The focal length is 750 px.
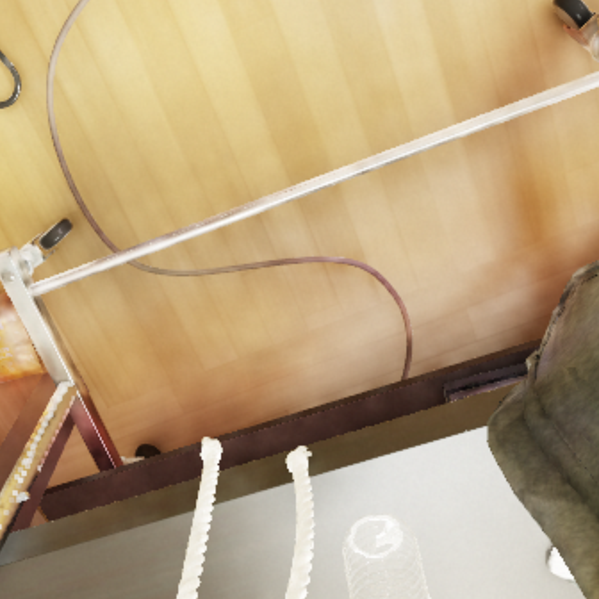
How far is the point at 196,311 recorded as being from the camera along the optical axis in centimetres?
103.4

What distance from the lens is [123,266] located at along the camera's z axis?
1.008 metres

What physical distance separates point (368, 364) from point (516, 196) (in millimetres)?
290

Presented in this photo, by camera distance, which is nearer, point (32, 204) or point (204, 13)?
point (204, 13)

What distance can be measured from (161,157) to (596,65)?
523 mm

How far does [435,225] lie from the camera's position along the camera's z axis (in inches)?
39.58

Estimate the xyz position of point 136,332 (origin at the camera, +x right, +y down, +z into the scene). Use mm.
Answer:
(-228, 47, 1042)

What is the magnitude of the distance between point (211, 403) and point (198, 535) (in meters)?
0.594

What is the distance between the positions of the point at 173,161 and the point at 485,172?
15.28 inches

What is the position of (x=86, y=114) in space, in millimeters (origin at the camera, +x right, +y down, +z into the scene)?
(-260, -220, 940)

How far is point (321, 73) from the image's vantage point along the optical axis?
0.936 m

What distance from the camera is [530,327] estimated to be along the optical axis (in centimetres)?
106.0

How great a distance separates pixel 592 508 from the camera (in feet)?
1.385

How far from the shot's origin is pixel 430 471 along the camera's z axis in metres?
0.605

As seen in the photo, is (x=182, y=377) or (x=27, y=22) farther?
(x=182, y=377)

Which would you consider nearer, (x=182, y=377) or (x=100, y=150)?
(x=100, y=150)

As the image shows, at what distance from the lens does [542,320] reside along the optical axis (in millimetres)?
1057
